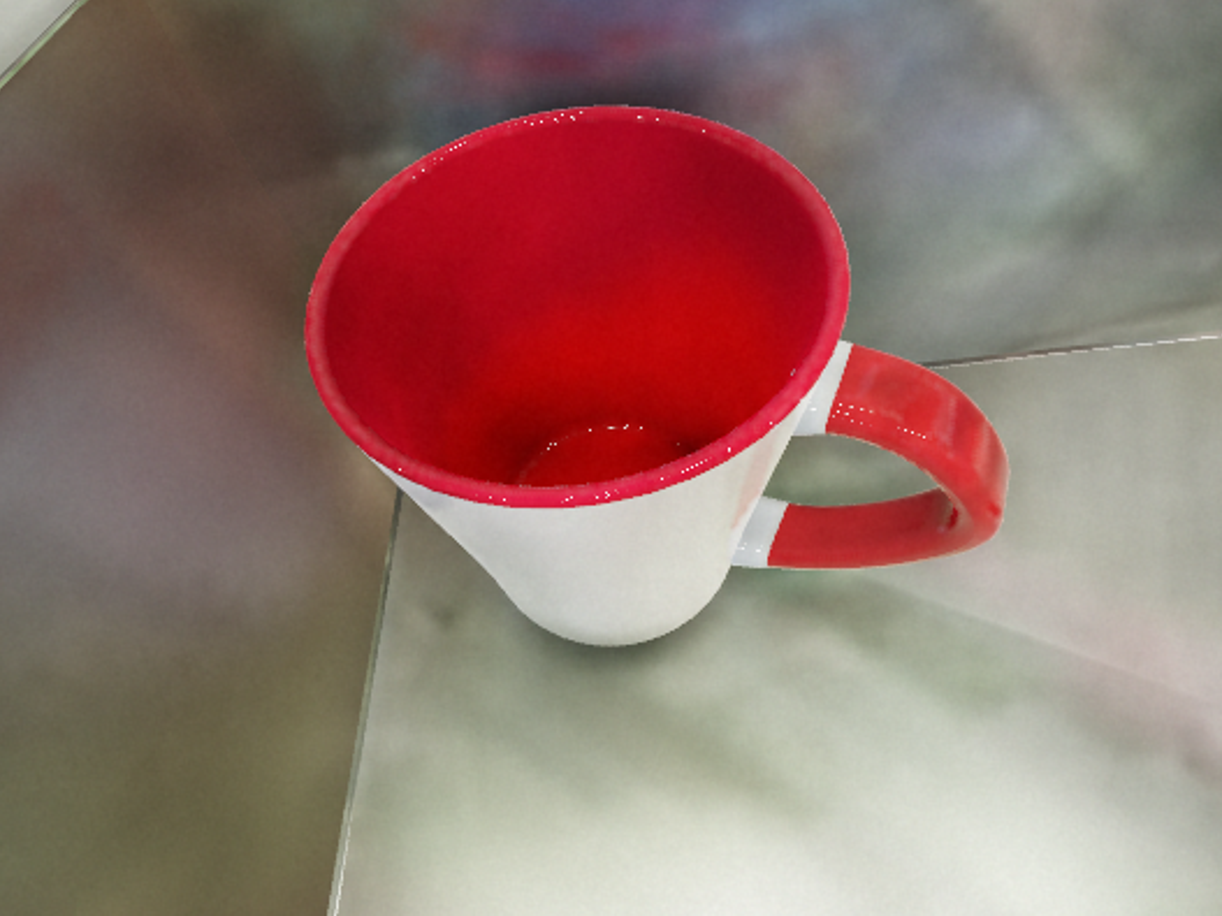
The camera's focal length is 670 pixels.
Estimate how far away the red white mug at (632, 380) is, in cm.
15.4
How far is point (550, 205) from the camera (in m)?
0.149
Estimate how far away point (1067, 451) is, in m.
0.194
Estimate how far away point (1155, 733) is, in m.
0.157
